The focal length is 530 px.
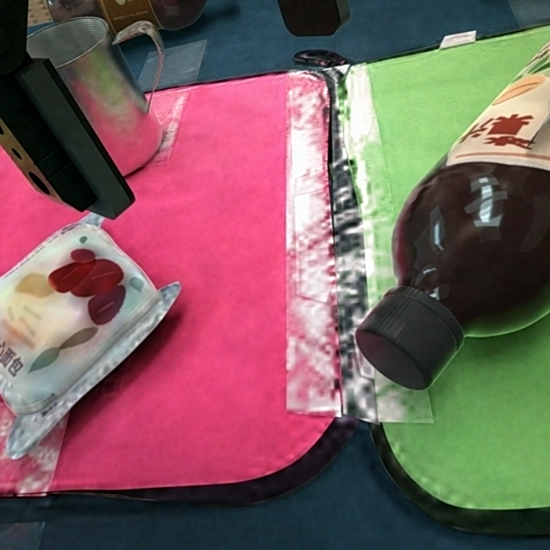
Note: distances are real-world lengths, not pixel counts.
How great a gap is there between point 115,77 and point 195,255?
0.390ft

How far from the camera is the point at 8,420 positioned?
0.233m

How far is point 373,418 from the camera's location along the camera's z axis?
19.7 centimetres

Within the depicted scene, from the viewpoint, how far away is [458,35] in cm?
35.5

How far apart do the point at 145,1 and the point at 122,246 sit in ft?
0.822

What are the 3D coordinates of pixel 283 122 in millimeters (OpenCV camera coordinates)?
(6, -98, 336)

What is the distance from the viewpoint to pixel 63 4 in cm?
42.6

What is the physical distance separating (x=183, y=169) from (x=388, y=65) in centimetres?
15.5

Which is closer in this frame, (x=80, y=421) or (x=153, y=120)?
(x=80, y=421)

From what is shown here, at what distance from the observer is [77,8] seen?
0.427 m

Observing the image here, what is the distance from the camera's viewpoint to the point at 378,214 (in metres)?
0.264

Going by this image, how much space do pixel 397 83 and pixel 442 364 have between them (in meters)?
0.227

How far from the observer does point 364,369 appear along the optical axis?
0.690ft

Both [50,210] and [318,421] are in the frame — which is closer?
[318,421]

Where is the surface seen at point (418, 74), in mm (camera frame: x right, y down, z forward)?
(92, -128, 337)

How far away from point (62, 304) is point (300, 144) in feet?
0.539

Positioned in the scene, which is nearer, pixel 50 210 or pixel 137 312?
pixel 137 312

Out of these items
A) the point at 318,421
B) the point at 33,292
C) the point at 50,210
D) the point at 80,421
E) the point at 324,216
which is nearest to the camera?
the point at 318,421

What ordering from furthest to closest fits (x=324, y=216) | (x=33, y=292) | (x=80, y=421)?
(x=324, y=216) → (x=33, y=292) → (x=80, y=421)

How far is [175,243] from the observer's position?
28.4 cm

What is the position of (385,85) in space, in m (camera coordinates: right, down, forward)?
(0.071, -0.122, 0.337)

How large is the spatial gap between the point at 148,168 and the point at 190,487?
209mm

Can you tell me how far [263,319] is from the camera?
0.238 meters
